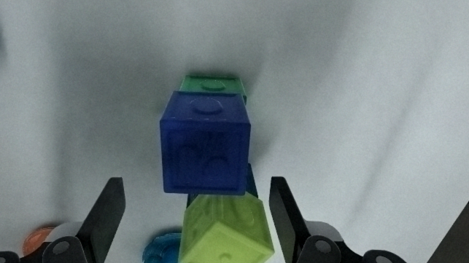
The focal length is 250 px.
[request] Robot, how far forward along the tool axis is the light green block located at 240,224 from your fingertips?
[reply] 3 cm.
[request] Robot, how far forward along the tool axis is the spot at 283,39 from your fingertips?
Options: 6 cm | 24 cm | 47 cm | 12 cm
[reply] 12 cm
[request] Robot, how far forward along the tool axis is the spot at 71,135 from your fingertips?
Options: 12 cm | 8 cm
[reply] 12 cm
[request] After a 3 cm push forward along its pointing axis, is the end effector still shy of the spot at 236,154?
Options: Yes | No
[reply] No
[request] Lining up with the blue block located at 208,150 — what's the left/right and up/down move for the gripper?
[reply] 1 cm right; 1 cm up.
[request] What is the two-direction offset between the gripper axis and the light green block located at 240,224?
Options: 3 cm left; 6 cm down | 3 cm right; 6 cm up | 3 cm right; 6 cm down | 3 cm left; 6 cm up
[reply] 3 cm right; 6 cm down
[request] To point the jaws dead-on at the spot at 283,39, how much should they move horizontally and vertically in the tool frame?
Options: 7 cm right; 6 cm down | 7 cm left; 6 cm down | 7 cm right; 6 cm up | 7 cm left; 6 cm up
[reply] 7 cm right; 6 cm up
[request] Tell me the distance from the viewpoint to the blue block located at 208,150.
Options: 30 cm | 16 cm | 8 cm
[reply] 16 cm
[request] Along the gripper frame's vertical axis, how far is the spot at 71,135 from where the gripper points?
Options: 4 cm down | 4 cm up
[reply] 4 cm down
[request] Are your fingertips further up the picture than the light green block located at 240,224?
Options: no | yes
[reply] yes
